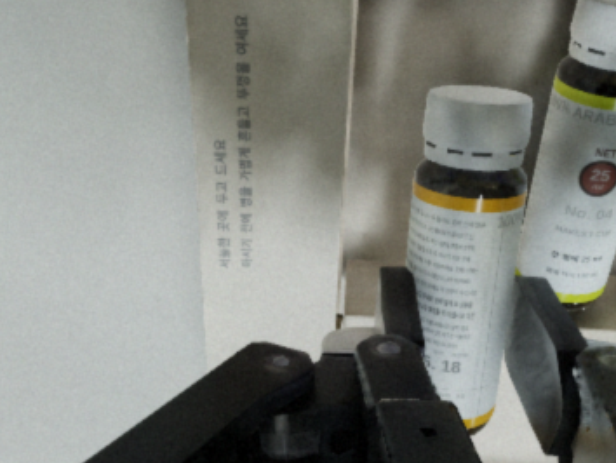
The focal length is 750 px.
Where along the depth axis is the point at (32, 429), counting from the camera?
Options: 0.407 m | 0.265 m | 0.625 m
0.265 m
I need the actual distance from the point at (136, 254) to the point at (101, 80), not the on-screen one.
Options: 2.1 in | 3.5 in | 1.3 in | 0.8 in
2.1 in
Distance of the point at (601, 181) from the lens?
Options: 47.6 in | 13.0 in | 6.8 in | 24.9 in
6.8 in
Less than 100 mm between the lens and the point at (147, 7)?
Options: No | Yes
No
